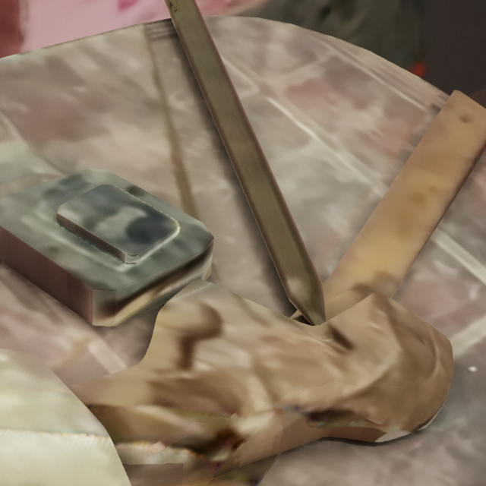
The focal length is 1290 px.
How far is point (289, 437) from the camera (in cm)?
43.2
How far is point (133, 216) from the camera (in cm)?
47.7
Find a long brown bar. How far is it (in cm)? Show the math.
Position in the image: (199, 43)
Edges: (233, 166), (264, 153)
Size in pixels = sqrt((264 - 233)^2 + (166 - 153)^2) = 34 px
Actual size ≈ 1.4 cm
Depth = focal length * actual size / size in pixels = 1290 * 1.4 / 34 = 53.1 cm
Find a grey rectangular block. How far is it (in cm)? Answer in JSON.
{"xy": [83, 241], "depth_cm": 47.4}
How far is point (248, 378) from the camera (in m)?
0.426
